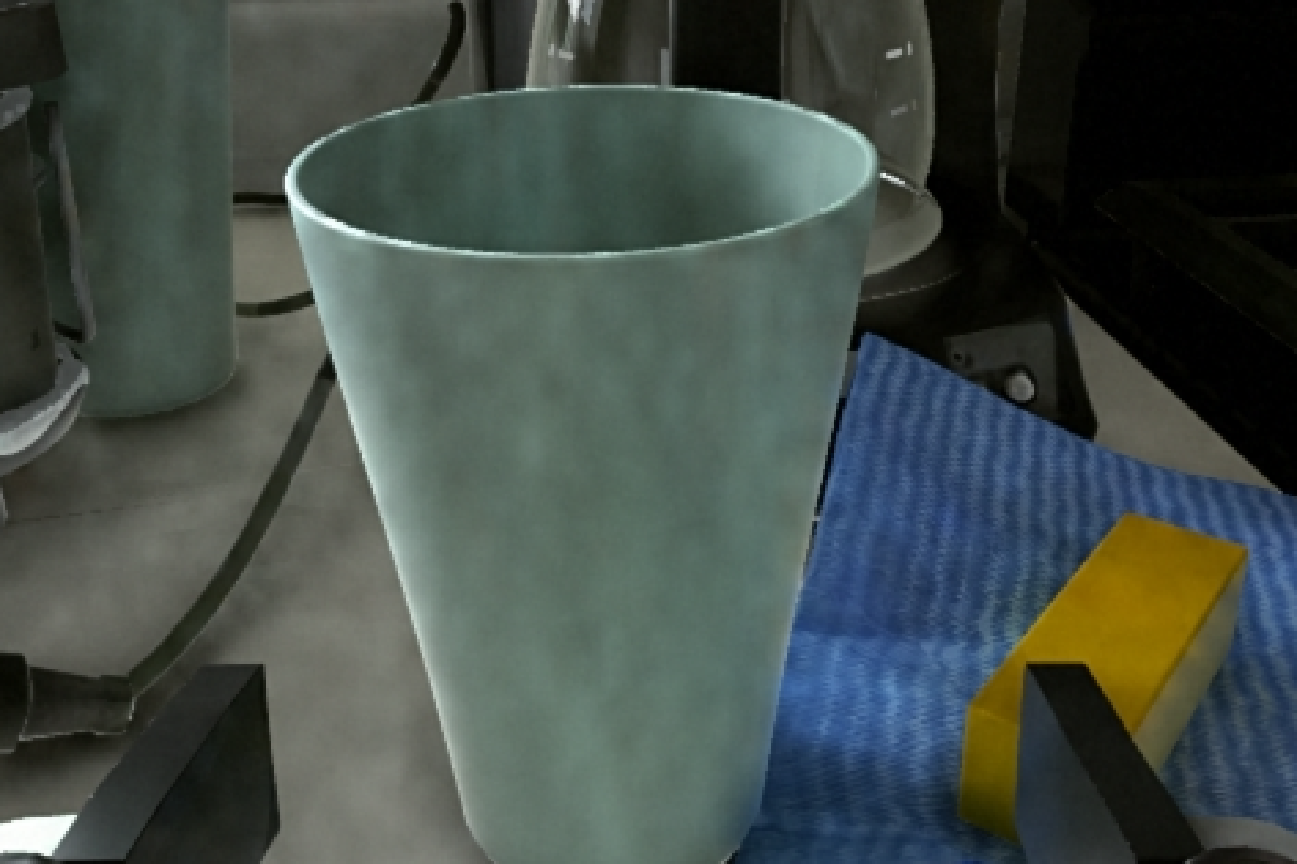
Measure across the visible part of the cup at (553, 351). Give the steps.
Real size ≈ 13.6 cm
Edges: (473, 836), (598, 85)
Apparent size = √((598 − 473)² + (836 − 85)²) = 761 px
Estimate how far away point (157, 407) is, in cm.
39.2
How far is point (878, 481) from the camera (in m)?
0.306
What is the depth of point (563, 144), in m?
0.238
